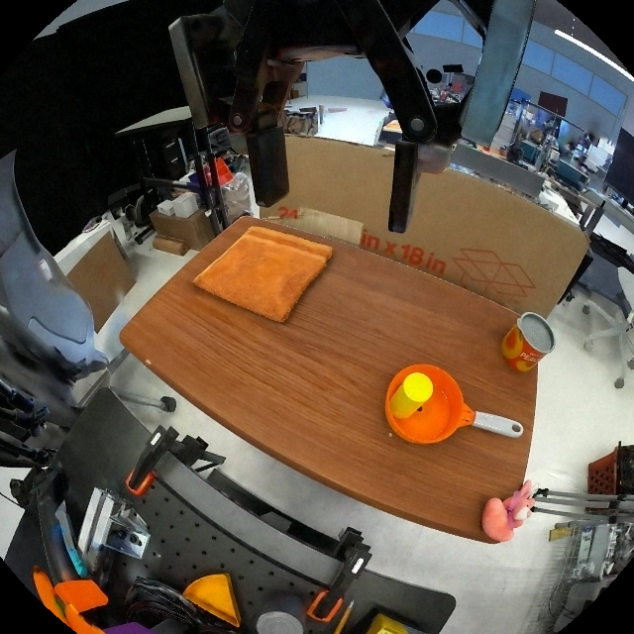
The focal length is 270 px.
(1) Using depth, how far is the orange folded towel at (x=268, y=255) from the clamp at (x=139, y=475)? Reply in plain English.
Solution: roughly 14.8 inches
(2) How do the orange folded towel at (x=268, y=255) and the pink plush toy at (x=519, y=505) compare, which is closer to the camera? Reply in plain English.
Solution: It's the pink plush toy.
(3) Is it more than 20 inches from the camera to the clamp at (x=139, y=475)? Reply YES or NO.
Solution: NO
(4) Need the closer of point (x=413, y=367) and point (x=335, y=174) to the camera. Reply in plain English.
Solution: Pretty sure it's point (x=413, y=367).
(5) What distance separates point (x=313, y=346) from the orange pan at (x=448, y=399)? Reply in plain English.
Solution: Somewhere around 7.0 inches.
(6) Between the orange pan at (x=448, y=399) and point (x=313, y=346), which is further from where the shot was taken? Reply in plain English.
Solution: Point (x=313, y=346) sits farther back.
(7) What's the range from the camera to point (x=515, y=478)? Reply in plain English.
Solution: Close to 8.8 inches.
